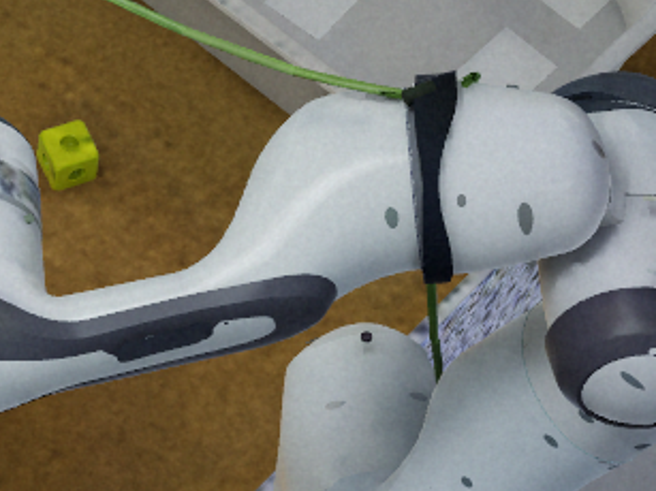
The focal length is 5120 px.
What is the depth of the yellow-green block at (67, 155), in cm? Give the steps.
Real size ≈ 4.4 cm
Endpoints: (58, 126), (77, 185)
Apparent size = √((77 - 58)² + (185 - 126)²) = 62 px
Distance = focal length · real size / apparent size = 5120 · 4.4 / 62 = 363.4 cm
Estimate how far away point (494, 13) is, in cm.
362.6
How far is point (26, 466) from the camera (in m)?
3.427
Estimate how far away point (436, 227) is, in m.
2.866
